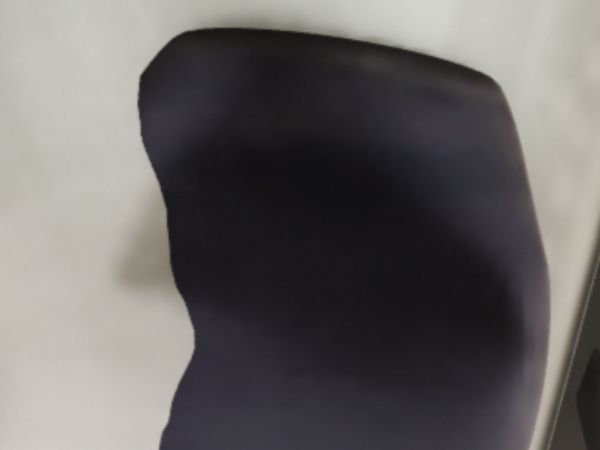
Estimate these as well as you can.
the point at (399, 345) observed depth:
14 centimeters
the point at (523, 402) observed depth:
15 centimeters
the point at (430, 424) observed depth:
14 centimeters
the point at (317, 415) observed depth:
15 centimeters
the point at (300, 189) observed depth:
14 centimeters
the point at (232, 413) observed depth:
15 centimeters
